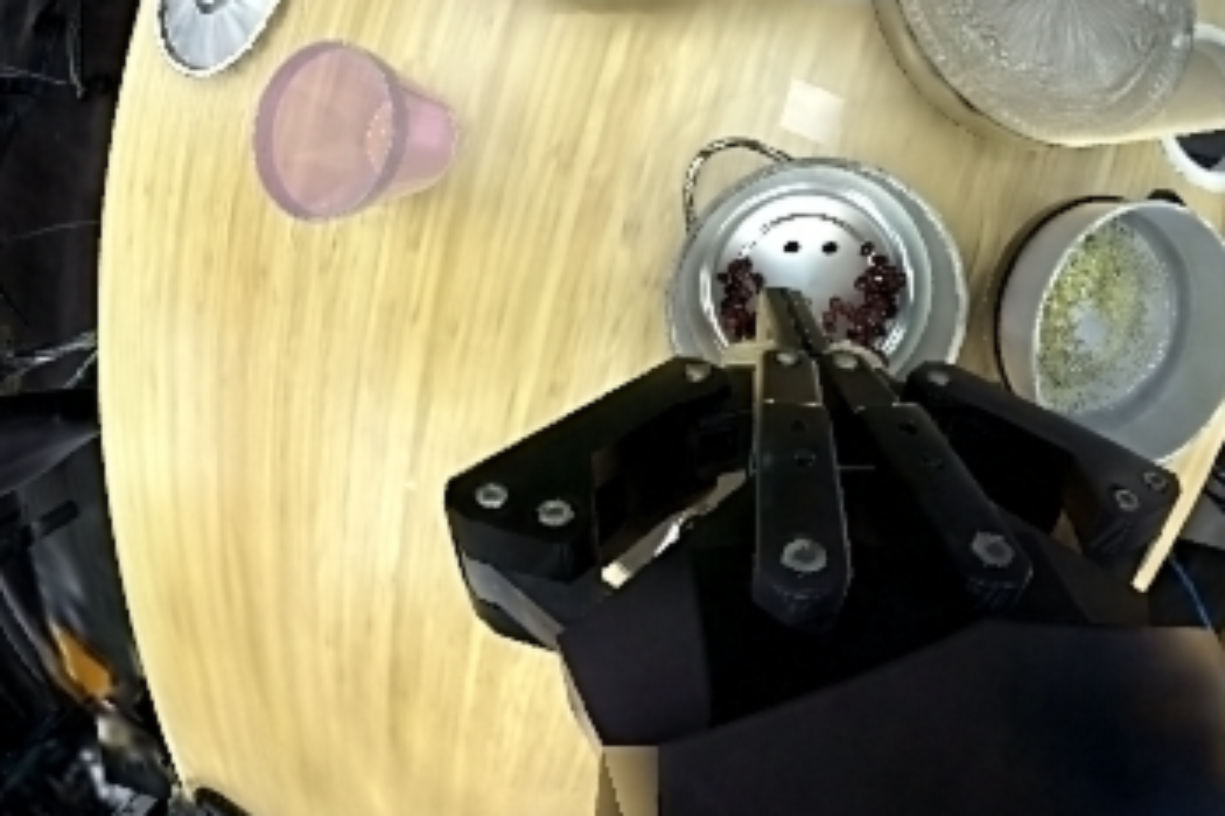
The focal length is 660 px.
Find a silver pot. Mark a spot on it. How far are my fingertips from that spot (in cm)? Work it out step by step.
Where the fingertips would meet: at (779, 321), depth ≈ 17.4 cm
Silver pot: at (757, 204), depth ≈ 29.4 cm
Ahead = object depth − fingertip depth = 29.4 − 17.4 = 12.0 cm
Right of the fingertips ≈ 0.5 cm
Down from the fingertips ≈ -5.6 cm
Distance = √(ahead² + right² + down²) = √(12.0² + 0.5² + (-5.6)²) = 13.3 cm
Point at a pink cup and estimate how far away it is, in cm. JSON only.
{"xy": [397, 141], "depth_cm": 22.4}
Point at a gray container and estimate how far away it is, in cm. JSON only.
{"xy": [1181, 362], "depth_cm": 28.2}
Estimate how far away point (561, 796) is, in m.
0.403
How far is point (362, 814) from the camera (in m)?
0.439
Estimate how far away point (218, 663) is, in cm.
40.7
